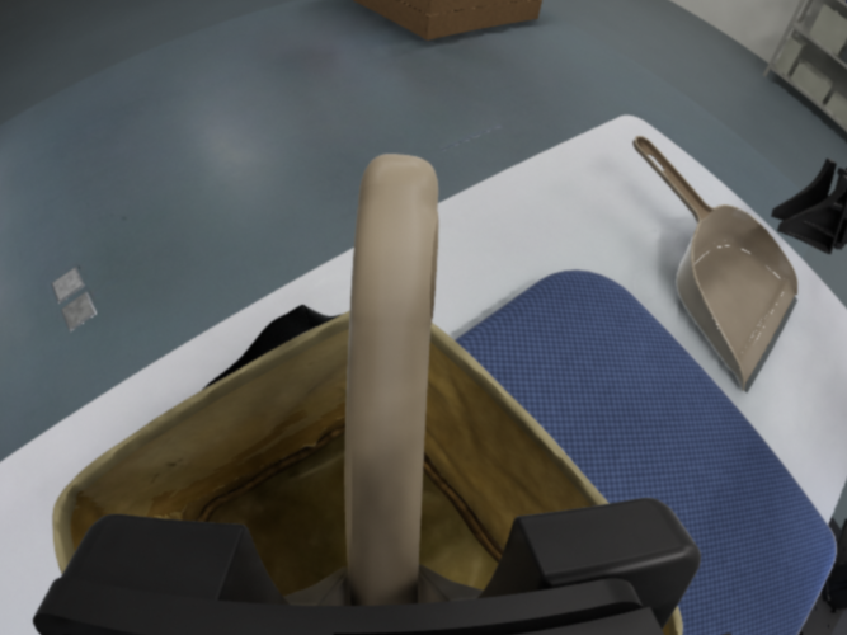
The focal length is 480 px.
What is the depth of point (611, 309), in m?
0.43
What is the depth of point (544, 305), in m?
0.43
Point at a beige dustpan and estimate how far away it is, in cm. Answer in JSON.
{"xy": [749, 288], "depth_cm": 51.1}
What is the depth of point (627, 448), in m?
0.36
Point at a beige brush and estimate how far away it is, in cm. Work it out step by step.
Location: (398, 441)
Opposite edges: (346, 378), (427, 382)
Size in pixels = sqrt((427 - 346)^2 + (382 - 378)^2) = 81 px
Actual size ≈ 2.1 cm
Depth = focal length * actual size / size in pixels = 480 * 2.1 / 81 = 12.4 cm
